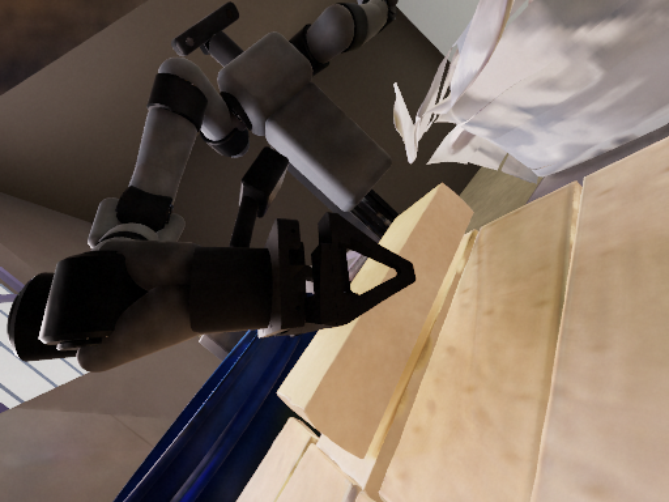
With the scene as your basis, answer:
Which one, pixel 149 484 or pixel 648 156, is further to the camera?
pixel 149 484

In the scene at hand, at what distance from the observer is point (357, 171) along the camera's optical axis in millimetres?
611

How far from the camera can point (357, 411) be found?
0.14 m

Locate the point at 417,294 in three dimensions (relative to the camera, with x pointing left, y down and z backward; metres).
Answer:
(-0.060, 0.032, -0.187)

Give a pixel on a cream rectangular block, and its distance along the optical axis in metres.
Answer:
(488, 403), 0.117 metres

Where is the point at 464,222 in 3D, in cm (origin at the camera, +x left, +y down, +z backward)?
(-11.8, -2.5, -23.5)

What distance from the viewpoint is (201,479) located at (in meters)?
0.29

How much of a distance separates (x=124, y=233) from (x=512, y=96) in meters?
0.46

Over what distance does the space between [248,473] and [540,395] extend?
0.34m

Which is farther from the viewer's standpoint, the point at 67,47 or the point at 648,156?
the point at 67,47

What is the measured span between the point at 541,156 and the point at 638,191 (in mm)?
177

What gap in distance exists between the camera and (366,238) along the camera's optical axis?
0.17 meters

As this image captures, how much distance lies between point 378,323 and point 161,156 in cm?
47.0

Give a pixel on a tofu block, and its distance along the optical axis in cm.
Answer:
[328, 379], 14.4 cm

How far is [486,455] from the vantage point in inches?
4.03

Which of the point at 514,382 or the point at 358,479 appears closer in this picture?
the point at 514,382

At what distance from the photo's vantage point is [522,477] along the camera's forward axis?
0.09 metres

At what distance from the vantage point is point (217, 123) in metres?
0.55

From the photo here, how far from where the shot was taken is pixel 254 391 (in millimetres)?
341
